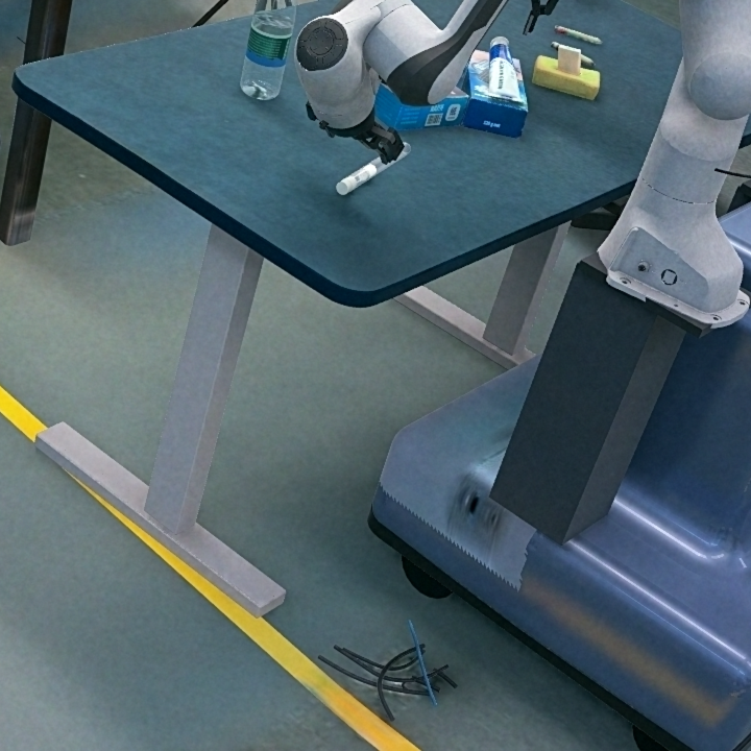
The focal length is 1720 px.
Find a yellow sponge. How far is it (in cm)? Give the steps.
Position in the image: (547, 66)
Edge pixels: (534, 68), (599, 86)
Size in pixels = √((599 - 534)² + (86 - 68)²) = 67 px
Real size ≈ 11.6 cm
Distance = focal length · real size / size in pixels = 1720 · 11.6 / 67 = 297.8 cm
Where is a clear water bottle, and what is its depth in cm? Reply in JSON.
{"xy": [256, 69], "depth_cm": 268.4}
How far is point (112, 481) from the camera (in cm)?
301.5
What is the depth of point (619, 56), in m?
3.187
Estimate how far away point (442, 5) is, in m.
3.226
